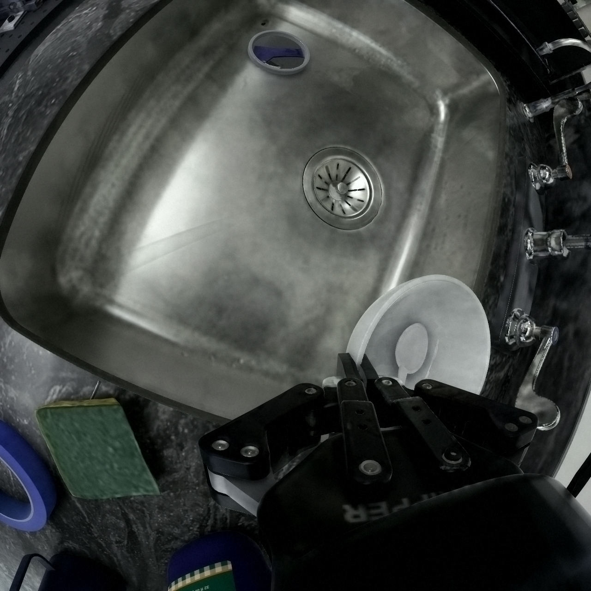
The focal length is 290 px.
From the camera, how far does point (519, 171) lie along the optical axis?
0.851 ft

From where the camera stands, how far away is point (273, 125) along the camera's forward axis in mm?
321

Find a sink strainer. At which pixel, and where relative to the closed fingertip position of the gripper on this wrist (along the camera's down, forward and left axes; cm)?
(355, 197), offset (-17.9, 20.9, -5.0)

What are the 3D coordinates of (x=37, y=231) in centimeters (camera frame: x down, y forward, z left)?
(-5.7, 18.2, 23.2)

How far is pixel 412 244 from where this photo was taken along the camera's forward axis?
370 mm

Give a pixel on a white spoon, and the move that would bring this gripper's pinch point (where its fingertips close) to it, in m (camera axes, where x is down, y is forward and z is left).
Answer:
[415, 352], offset (0.000, 0.038, -0.060)

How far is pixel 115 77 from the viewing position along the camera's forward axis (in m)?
0.176

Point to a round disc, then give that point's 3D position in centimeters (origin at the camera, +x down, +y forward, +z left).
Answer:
(262, 50), at (-34.1, 29.9, 4.6)

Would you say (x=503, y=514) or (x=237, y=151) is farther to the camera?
(x=237, y=151)

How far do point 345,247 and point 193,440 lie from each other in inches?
10.98

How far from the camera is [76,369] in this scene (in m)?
0.147

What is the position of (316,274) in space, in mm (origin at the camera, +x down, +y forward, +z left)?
(-26, 347, -25)

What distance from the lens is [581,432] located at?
16.8 cm

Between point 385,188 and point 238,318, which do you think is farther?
point 385,188

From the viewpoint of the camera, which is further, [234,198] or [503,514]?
[234,198]

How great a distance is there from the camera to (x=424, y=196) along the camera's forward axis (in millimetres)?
376

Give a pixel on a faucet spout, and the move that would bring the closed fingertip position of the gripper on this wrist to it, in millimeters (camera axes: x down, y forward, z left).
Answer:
[574, 244], offset (-95, 23, -247)

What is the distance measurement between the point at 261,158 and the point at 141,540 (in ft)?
1.376

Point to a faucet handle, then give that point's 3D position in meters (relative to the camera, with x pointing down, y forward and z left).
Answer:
(534, 403), at (0.086, 0.162, -0.190)

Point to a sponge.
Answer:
(71, 431)

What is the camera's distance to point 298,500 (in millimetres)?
61

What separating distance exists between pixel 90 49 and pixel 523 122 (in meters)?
0.523

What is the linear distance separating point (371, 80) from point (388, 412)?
0.469m
